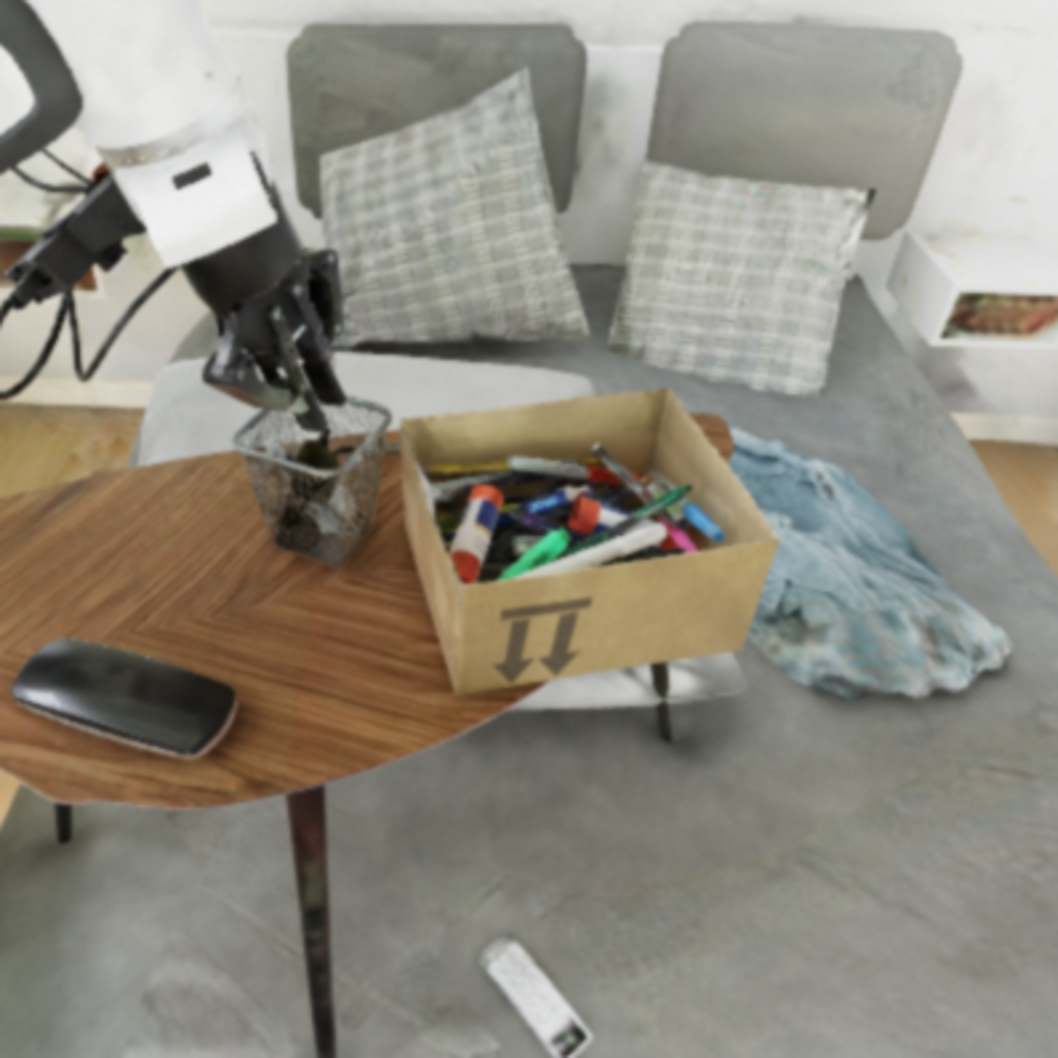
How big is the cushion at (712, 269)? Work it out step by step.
Physical span ≈ 44.9 cm
Edge pixels: (626, 253), (841, 295)
Span in the image = √((841 - 626)² + (295 - 253)²) = 219 px
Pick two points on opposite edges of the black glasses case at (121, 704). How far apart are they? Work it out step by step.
Physical span ≈ 6.3 cm
Edge pixels: (111, 738), (138, 655)
Span in the image = √((138 - 111)² + (738 - 655)²) = 87 px
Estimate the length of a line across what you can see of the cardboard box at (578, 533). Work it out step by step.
Physical span ≈ 25.7 cm
Edge pixels: (415, 559), (756, 505)
Span in the image = √((756 - 415)² + (559 - 505)²) = 345 px
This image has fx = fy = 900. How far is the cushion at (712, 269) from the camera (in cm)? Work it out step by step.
Distance from the camera = focal length × physical span / span in the image = 900 × 44.9 / 219 = 184.5 cm
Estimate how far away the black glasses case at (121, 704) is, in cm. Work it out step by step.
Distance from the camera = focal length × physical span / span in the image = 900 × 6.3 / 87 = 65.2 cm
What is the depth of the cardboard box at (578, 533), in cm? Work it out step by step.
Distance from the camera = focal length × physical span / span in the image = 900 × 25.7 / 345 = 67.0 cm
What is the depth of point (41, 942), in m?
1.00
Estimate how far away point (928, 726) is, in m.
1.25
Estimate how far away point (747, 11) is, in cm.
197.9
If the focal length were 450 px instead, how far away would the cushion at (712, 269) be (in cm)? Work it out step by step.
Distance from the camera = focal length × physical span / span in the image = 450 × 44.9 / 219 = 92.3 cm
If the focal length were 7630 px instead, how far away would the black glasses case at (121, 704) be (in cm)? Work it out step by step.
Distance from the camera = focal length × physical span / span in the image = 7630 × 6.3 / 87 = 552.5 cm
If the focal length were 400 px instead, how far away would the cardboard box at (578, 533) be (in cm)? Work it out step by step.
Distance from the camera = focal length × physical span / span in the image = 400 × 25.7 / 345 = 29.8 cm
